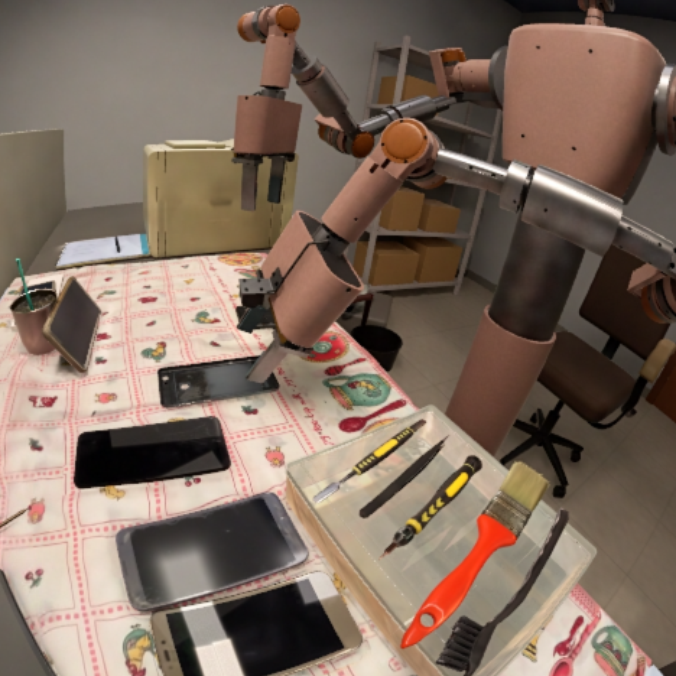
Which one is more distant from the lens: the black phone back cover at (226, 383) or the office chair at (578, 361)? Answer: My answer is the office chair.
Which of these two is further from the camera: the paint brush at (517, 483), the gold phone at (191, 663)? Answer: I think the paint brush.
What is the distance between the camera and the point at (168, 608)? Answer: The depth is 21.3 cm.
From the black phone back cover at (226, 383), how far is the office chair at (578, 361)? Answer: 135.8 cm
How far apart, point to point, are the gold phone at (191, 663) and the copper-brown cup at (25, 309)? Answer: Approximately 49.7 cm.
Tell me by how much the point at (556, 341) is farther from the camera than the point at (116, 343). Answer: Roughly 89.8 cm farther from the camera.
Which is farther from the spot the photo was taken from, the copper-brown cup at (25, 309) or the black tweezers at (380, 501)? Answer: The copper-brown cup is deeper.
